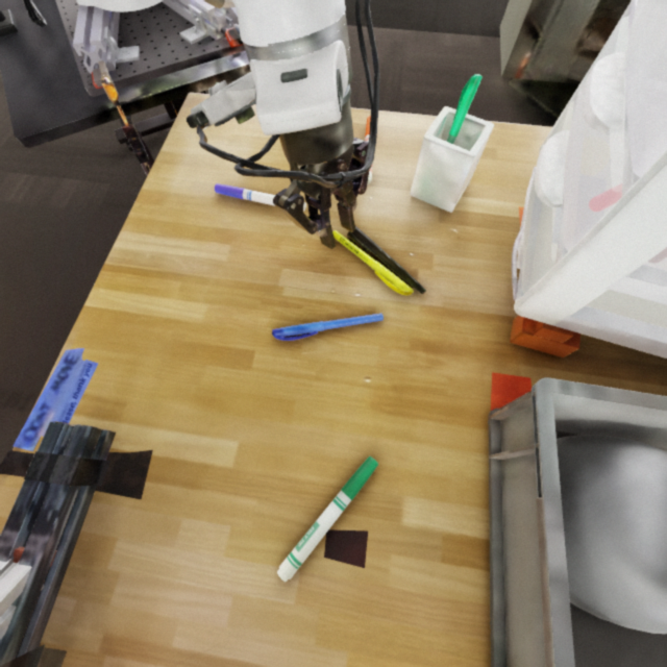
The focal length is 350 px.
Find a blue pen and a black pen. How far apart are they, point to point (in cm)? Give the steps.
Blue pen: at (336, 323), depth ≈ 42.8 cm
Black pen: at (398, 269), depth ≈ 45.6 cm
Difference in the image plane ≈ 10.8 cm
Depth difference = 45.6 - 42.8 = 2.8 cm
Distance = √(difference in the image plane² + depth difference²) = √(10.8² + 2.8²) = 11.2 cm
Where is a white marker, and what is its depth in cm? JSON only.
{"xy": [299, 558], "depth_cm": 32.9}
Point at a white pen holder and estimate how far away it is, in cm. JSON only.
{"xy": [443, 182], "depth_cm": 47.0}
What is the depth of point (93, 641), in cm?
31.8
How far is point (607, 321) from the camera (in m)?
0.35
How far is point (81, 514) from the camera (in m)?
0.35
